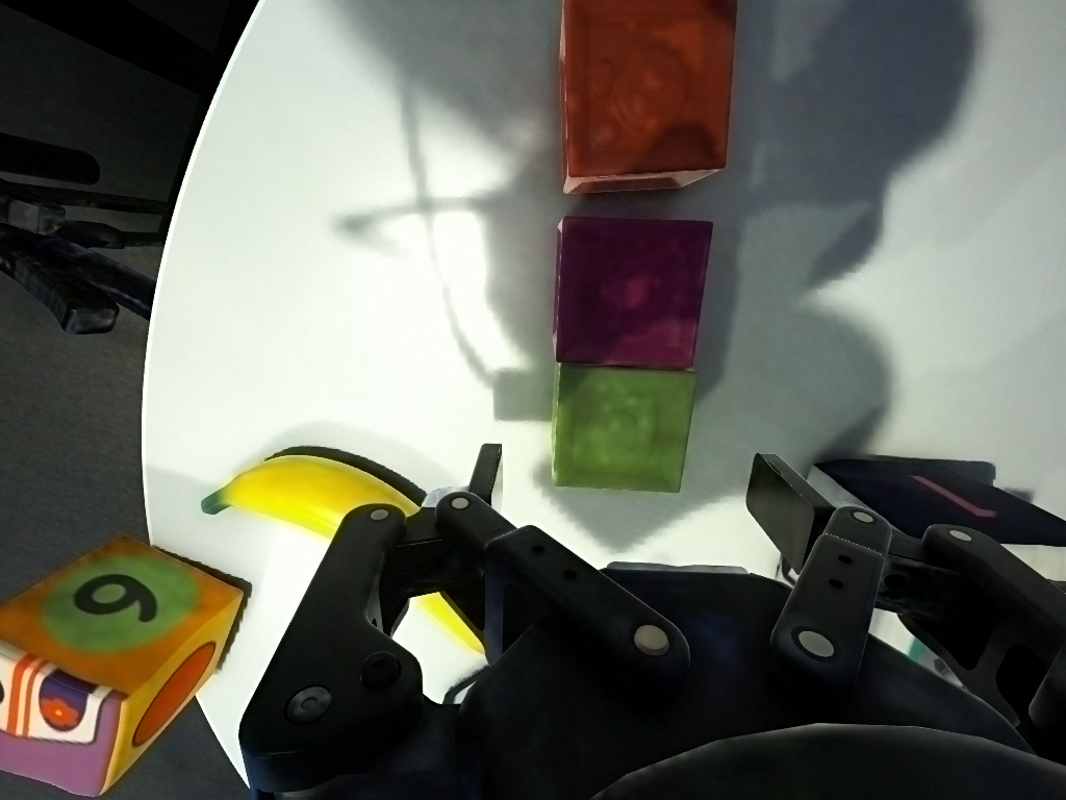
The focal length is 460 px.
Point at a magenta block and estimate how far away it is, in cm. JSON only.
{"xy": [630, 320], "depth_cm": 17.7}
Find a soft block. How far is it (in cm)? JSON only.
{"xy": [60, 654], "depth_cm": 21.0}
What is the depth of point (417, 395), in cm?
24.2
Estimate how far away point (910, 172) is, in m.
0.205
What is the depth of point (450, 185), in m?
0.211
